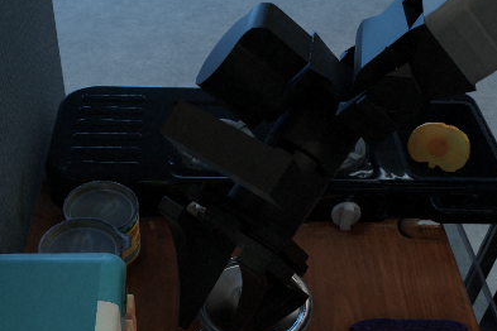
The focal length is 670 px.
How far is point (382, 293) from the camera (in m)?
0.60
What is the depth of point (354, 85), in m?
0.42
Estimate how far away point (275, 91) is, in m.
0.44
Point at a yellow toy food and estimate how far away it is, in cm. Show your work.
Pixel: (429, 142)
Opposite edges: (409, 136), (468, 155)
Size in pixels = √((468 - 409)² + (155 - 136)²) = 62 px
Actual size ≈ 6.3 cm
Distance from the camera = focal length × actual size / size in pixels = 670 × 6.3 / 62 = 68.1 cm
